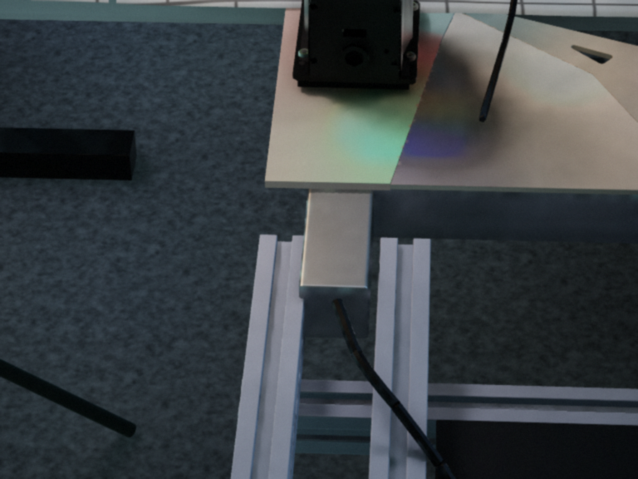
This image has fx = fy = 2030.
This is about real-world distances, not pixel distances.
The spot at [603, 164] lies at a distance from the spot at [555, 75] of about 0.3 ft.
The distance between the camera and the spot at [555, 75] comes out to 4.3 ft.
The depth of the spot at [26, 365] is 7.2 ft.
Relative to the camera, the spot at [154, 279] sits at a depth of 7.5 ft.
